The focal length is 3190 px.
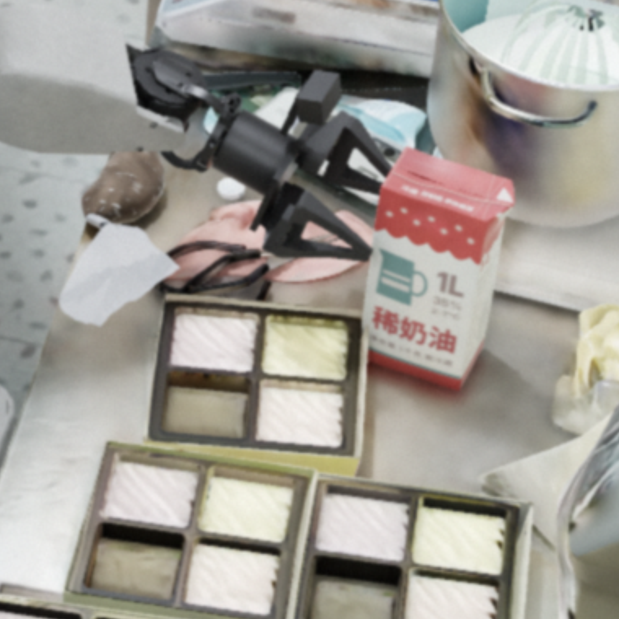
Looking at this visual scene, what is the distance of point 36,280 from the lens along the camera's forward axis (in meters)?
3.939

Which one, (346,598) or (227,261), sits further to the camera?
(227,261)

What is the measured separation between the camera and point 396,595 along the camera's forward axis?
8.309ft

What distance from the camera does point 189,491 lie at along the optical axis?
101.65 inches

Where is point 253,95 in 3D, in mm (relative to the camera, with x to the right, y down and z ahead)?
(-53, -201, 2984)

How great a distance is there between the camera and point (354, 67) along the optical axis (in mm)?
3016

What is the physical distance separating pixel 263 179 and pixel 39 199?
4.624 feet

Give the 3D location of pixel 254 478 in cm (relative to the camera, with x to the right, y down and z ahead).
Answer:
(-4.4, 13.7, 259.5)

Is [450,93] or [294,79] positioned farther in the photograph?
[294,79]

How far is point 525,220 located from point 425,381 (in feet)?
0.564

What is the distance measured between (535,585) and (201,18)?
705mm

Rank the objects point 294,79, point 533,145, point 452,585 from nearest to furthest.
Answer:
point 452,585 < point 533,145 < point 294,79

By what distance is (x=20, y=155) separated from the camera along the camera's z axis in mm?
4106

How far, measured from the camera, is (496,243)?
104.66 inches

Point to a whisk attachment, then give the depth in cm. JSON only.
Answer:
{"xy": [580, 21], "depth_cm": 275.5}

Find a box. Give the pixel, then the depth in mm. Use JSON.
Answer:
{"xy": [311, 378], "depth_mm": 2678}

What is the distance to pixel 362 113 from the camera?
2.975 m

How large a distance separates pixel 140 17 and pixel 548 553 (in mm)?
1871

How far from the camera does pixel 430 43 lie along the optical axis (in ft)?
9.718
